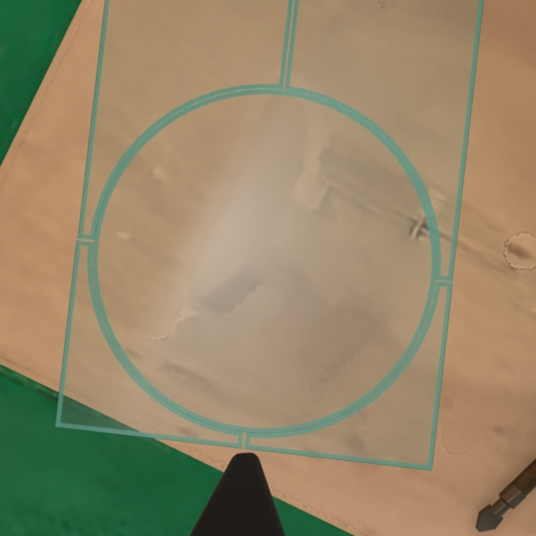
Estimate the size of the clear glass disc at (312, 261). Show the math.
True span ≈ 18.2 cm
Edges: (92, 261), (436, 261)
Span in the image = 436 - 92 = 344 px
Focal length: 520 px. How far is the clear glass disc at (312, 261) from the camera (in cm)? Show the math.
Depth = focal length × true span / span in the image = 520 × 18.2 / 344 = 27.5 cm
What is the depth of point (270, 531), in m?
0.074
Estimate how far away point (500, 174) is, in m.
0.279
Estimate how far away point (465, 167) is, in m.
0.279
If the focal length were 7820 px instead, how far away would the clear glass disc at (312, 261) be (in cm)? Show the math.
Depth = focal length × true span / span in the image = 7820 × 18.2 / 344 = 413.7 cm
